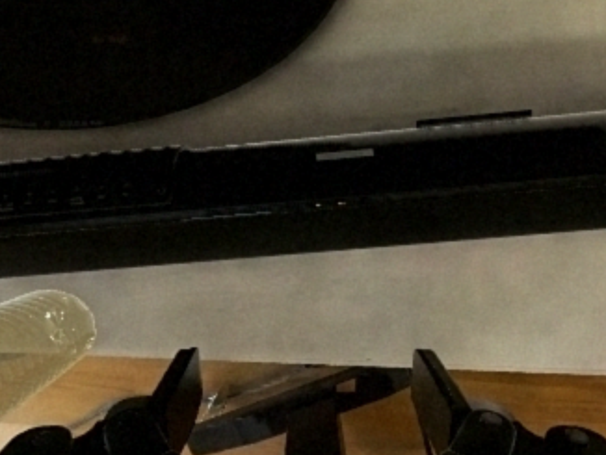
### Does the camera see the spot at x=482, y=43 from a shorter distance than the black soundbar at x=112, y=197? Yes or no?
no

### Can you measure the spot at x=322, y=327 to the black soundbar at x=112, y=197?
Roughly 7.0 inches in a straight line.

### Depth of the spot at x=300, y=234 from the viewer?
Maybe 8.3 inches.

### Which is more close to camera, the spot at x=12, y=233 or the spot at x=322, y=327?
It looks like the spot at x=12, y=233 is nearer.

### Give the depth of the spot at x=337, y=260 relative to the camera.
11.4 inches or so.

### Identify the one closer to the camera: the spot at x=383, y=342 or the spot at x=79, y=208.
the spot at x=79, y=208

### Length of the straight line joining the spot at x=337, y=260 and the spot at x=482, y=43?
My estimate is 7.0 inches.

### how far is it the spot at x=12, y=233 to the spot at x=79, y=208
Roughly 1.6 inches.

